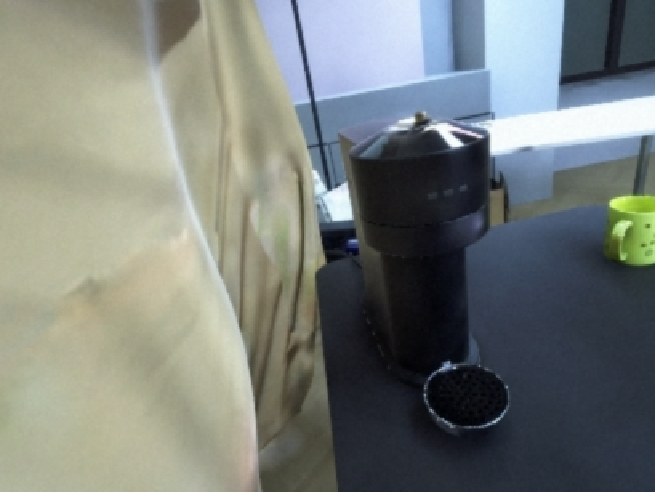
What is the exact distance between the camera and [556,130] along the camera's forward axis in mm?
1651

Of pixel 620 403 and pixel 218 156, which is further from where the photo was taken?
pixel 218 156

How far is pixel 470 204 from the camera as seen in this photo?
12.99 inches

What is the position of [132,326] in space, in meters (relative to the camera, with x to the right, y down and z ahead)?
(-0.146, 0.062, 0.302)

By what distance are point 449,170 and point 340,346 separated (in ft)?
1.127

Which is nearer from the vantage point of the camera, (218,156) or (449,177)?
(449,177)

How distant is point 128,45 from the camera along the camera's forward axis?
1.112ft

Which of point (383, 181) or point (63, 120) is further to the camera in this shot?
point (383, 181)

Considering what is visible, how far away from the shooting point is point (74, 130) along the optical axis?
0.276 meters

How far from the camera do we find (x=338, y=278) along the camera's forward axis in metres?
0.761

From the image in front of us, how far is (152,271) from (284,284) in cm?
69.9

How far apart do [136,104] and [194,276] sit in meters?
0.163

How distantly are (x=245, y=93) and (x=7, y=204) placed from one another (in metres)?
0.612

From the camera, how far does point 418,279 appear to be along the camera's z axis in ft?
1.305

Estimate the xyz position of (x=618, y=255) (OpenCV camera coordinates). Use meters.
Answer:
(0.476, 0.015, 0.563)

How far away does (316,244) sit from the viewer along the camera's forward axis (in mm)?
1033

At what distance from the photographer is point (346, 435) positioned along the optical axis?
0.422m
